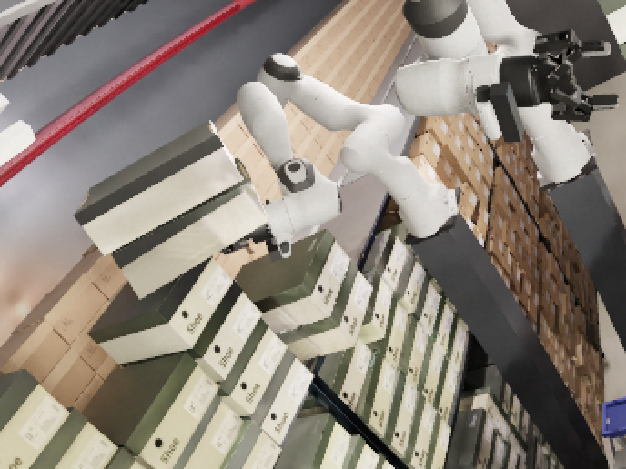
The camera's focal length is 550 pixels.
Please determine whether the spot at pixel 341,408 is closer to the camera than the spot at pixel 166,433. No
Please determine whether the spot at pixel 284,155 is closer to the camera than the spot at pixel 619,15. No
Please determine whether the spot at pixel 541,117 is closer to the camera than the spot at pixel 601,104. No
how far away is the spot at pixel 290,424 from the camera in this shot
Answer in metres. Approximately 1.36 metres
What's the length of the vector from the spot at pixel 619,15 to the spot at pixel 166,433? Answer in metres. Approximately 1.24 metres
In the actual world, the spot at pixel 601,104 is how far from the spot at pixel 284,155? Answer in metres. Approximately 0.90 metres
